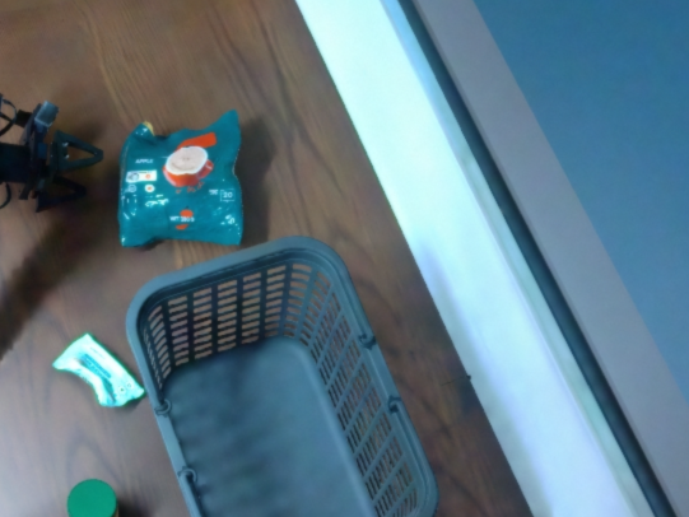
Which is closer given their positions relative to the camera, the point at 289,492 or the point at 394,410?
the point at 394,410

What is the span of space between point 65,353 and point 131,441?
0.522ft

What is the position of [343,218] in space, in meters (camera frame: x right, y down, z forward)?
(-0.002, -0.062, 2.347)

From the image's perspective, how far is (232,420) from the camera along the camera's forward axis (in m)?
2.16

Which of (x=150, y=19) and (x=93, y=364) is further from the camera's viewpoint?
(x=150, y=19)

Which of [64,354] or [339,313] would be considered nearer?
[339,313]

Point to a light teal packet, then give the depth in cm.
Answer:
[94,369], 217.1 cm

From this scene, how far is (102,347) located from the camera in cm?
221.5

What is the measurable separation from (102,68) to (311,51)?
13.40 inches

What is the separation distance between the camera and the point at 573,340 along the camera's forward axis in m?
1.92

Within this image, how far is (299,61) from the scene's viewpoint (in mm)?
2462

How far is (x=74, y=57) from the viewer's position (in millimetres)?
2420

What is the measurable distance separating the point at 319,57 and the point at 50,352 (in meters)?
0.66

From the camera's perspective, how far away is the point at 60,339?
2.21 m

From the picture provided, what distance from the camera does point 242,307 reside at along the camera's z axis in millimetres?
2094

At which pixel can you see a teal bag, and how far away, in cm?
(204,192), 225.3 cm

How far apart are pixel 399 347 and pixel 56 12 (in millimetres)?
791

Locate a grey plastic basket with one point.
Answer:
[315,498]

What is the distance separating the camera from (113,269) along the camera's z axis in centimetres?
226.9

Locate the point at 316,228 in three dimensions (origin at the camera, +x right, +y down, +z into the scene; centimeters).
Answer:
(-4.3, -4.6, 233.5)
